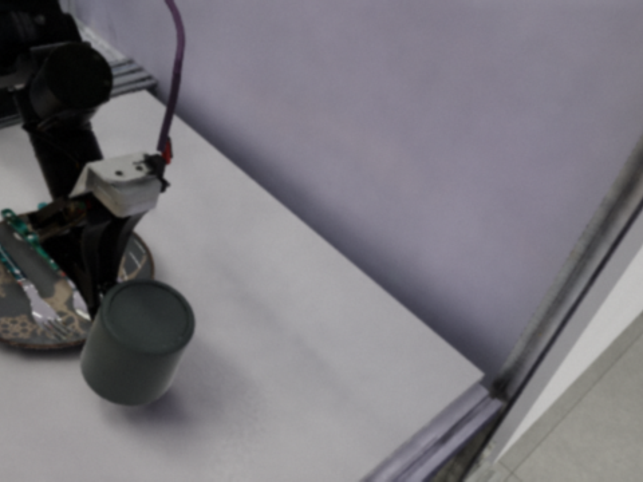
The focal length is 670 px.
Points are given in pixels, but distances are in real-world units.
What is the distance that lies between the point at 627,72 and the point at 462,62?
6.54 inches

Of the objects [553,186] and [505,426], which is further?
[505,426]

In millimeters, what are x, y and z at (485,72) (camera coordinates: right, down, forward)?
(165, -169, 683)

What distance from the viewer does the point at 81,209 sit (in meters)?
0.571

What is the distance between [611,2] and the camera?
57.3 centimetres

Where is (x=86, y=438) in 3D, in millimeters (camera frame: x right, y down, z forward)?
(-222, 187, 631)

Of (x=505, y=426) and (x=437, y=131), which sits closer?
(x=437, y=131)

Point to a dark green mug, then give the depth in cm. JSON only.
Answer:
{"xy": [153, 343], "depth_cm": 58.7}

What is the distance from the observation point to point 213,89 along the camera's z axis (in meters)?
1.022

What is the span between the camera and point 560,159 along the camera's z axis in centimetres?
66.1

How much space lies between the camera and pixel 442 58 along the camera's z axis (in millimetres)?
712

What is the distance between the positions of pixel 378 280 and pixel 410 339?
0.134 m

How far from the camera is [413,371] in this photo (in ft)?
2.515

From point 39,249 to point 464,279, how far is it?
49.7 cm

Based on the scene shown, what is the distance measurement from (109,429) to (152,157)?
271 millimetres

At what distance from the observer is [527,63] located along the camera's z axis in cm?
64.7

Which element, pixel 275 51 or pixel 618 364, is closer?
pixel 275 51

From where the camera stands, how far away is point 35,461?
0.605 meters
